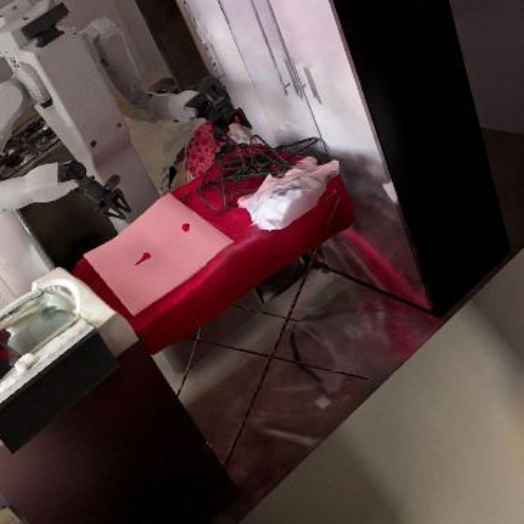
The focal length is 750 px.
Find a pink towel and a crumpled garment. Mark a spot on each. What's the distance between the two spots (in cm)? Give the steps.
Pink towel: pixel (168, 234), depth ≈ 258.5 cm
Crumpled garment: pixel (272, 203), depth ≈ 235.8 cm
Gap in the image plane ≈ 33.4 cm
Depth gap = 258.5 - 235.8 = 22.7 cm
Straight-line distance = sqrt(gap in the image plane^2 + depth gap^2) = sqrt(33.4^2 + 22.7^2) = 40.4 cm
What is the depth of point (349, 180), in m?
2.734
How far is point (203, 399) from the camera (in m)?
3.117
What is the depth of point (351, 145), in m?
2.587
